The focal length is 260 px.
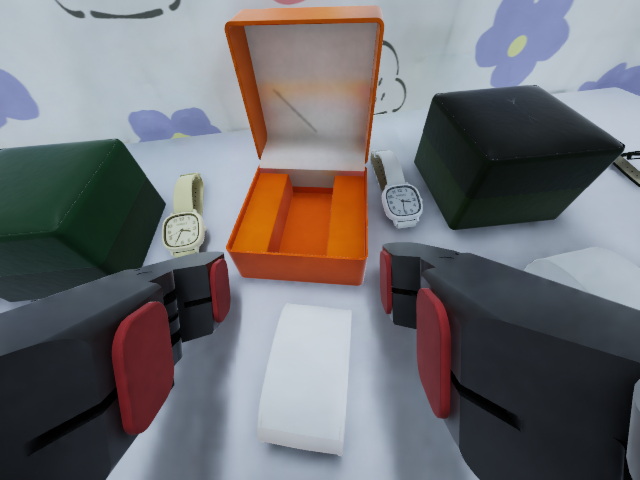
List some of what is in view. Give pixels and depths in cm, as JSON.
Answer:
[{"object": "white wristwatch", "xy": [402, 198], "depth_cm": 23.2}, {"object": "pale yellow-green wristwatch", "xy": [187, 235], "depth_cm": 21.9}]

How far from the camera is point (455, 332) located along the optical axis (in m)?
0.06

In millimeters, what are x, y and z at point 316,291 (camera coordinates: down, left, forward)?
(40, 3, 202)

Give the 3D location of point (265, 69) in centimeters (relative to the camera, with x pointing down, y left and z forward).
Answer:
(-13.9, 4.4, 21.0)

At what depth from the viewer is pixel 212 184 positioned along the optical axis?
0.29 metres

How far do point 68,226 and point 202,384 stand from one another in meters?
0.13

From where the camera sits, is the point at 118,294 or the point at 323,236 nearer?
the point at 118,294

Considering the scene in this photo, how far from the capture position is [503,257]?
214 mm

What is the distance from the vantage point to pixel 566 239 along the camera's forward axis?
222 mm

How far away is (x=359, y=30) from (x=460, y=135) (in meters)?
0.11

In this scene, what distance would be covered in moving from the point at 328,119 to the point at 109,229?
0.649ft

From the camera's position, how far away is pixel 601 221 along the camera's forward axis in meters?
0.23

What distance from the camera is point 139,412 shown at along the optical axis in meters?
0.07

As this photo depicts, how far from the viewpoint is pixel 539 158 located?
177 millimetres

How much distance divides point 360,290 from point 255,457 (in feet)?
0.39

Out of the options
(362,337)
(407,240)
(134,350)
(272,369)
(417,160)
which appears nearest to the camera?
(134,350)

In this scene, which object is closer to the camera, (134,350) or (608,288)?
(134,350)

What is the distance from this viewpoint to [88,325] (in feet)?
0.21
